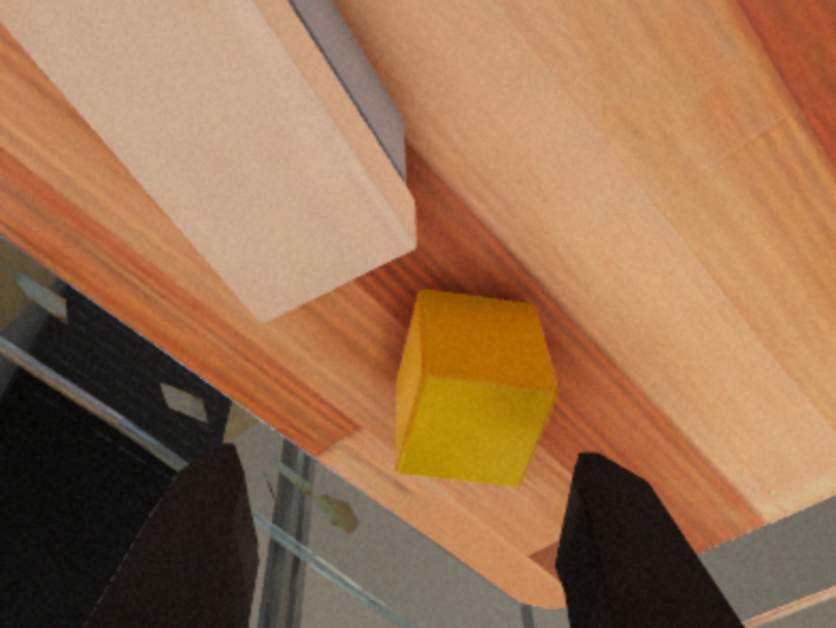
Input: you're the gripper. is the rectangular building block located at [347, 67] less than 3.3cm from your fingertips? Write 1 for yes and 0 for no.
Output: 0
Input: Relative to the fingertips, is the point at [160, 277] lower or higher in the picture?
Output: higher
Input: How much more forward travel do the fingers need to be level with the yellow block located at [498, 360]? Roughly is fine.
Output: 3cm
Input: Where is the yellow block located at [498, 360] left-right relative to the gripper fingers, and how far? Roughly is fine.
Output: 2cm to the right
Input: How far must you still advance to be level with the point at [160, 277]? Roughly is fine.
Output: 6cm
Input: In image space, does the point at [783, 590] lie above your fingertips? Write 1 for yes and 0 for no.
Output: 0
